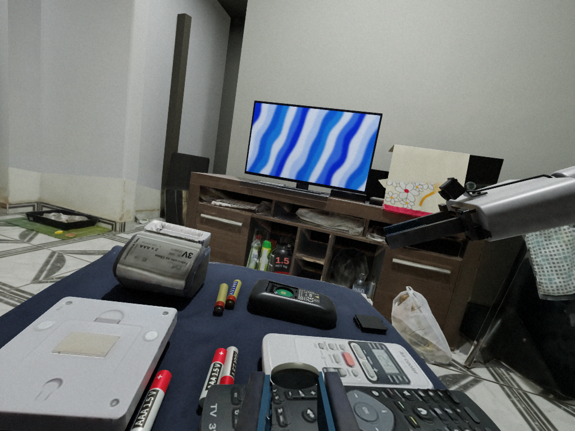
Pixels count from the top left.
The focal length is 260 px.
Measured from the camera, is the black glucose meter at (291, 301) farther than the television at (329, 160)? no
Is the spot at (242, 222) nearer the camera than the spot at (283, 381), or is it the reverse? the spot at (283, 381)
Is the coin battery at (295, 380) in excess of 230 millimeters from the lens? no
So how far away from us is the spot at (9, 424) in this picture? approximately 126 millimeters
